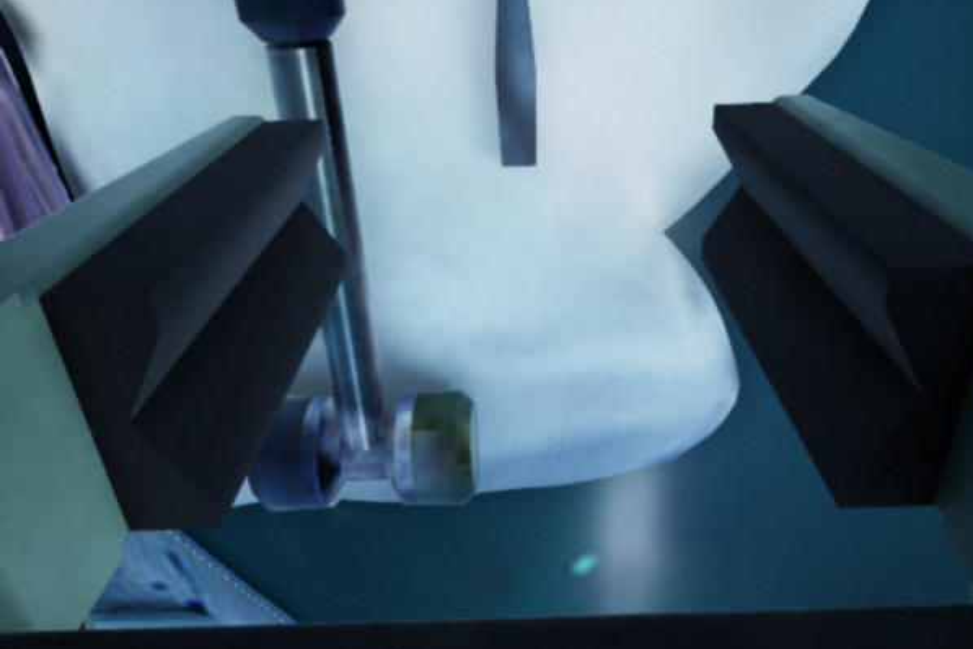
Distance from the fingertips to the surface at column 597, row 52: 7.3 cm.
Distance from the fingertips to the surface at column 616, row 455: 12.9 cm.
